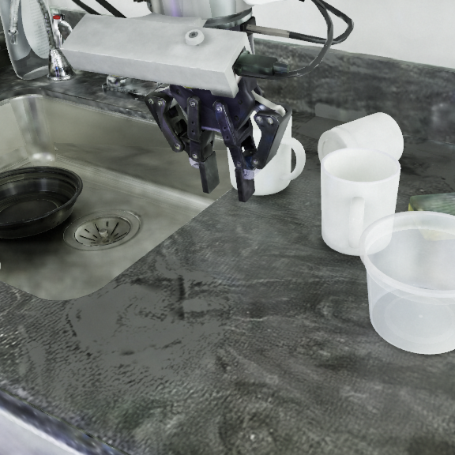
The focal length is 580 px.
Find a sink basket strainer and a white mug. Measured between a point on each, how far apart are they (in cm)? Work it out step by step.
Sink basket strainer: pixel (96, 227), depth: about 93.5 cm
White mug: pixel (352, 171), depth: about 61.9 cm
Difference across the image: about 39.4 cm
Depth difference = 93.5 - 61.9 = 31.6 cm
Distance = sqrt(difference across the image^2 + depth difference^2) = sqrt(39.4^2 + 31.6^2) = 50.5 cm
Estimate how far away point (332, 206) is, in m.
0.571
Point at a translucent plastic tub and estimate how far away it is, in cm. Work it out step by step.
Position in the image: (419, 253)
Edge pixels: (431, 211), (431, 353)
Size in pixels = 353 - 211 = 142 px
Physical size: about 12.7 cm
Depth = focal length * physical size / size in pixels = 580 * 12.7 / 142 = 51.9 cm
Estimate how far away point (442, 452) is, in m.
0.402
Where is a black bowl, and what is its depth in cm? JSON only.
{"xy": [55, 195], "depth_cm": 98.1}
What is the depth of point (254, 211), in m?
0.667
